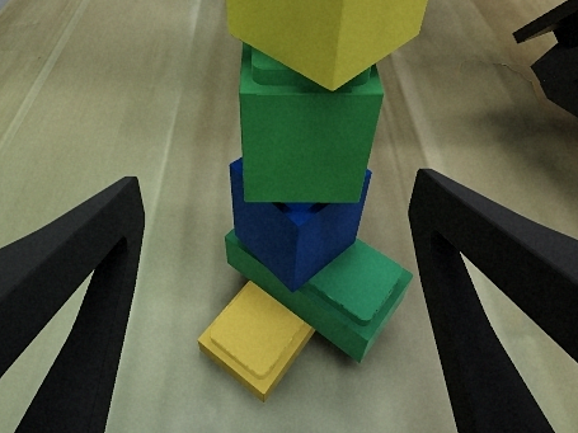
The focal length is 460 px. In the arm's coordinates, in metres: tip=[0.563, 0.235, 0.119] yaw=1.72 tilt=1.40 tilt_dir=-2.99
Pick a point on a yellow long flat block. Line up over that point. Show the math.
Yellow long flat block: at (253, 339)
Where the gripper would land: (271, 337)
Gap right in the image ≈ -0.006 m
Gap up in the image ≈ -0.001 m
Image right, in the arm's axes = (cos(yaw), sin(yaw)) = (cos(1.72), sin(1.72)) = (-0.149, 0.989)
Image up, in the arm's axes = (-sin(yaw), cos(yaw)) = (-0.989, -0.149)
Move = gap right × image right + gap up × image up = -0.006 × (-0.149, 0.989) + (-0.001) × (-0.989, -0.149) = (0.002, -0.006) m
New position = tip + move = (0.563, 0.235) + (0.002, -0.006) = (0.565, 0.229) m
Distance to move = √(0.002² + (-0.006)²) = 0.006 m
Already lined up (within 0.02 m)? 0.006 < 0.02, so yes
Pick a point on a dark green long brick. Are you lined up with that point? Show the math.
Dark green long brick: at (357, 300)
Where the gripper would land: (271, 337)
Gap right in the image ≈ 0.029 m
Gap up in the image ≈ 0.003 m
Image right, in the arm's axes = (cos(yaw), sin(yaw)) = (cos(1.72), sin(1.72)) = (-0.149, 0.989)
Image up, in the arm's axes = (-sin(yaw), cos(yaw)) = (-0.989, -0.149)
Move = gap right × image right + gap up × image up = 0.029 × (-0.149, 0.989) + 0.003 × (-0.989, -0.149) = (-0.007, 0.028) m
New position = tip + move = (0.563, 0.235) + (-0.007, 0.028) = (0.556, 0.263) m
Distance to move = √((-0.007)² + 0.028²) = 0.029 m
Lined up (within 0.02 m)? 0.029 ≥ 0.02, so no
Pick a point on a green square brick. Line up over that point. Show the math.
Green square brick: at (332, 146)
Where the gripper would land: (271, 337)
Gap right in the image ≈ 0.014 m
Gap up in the image ≈ 0.009 m
Image right, in the arm's axes = (cos(yaw), sin(yaw)) = (cos(1.72), sin(1.72)) = (-0.149, 0.989)
Image up, in the arm's axes = (-sin(yaw), cos(yaw)) = (-0.989, -0.149)
Move = gap right × image right + gap up × image up = 0.014 × (-0.149, 0.989) + 0.009 × (-0.989, -0.149) = (-0.011, 0.013) m
New position = tip + move = (0.563, 0.235) + (-0.011, 0.013) = (0.552, 0.248) m
Distance to move = √((-0.011)² + 0.013²) = 0.017 m
Already lined up (within 0.02 m)? 0.017 < 0.02, so yes
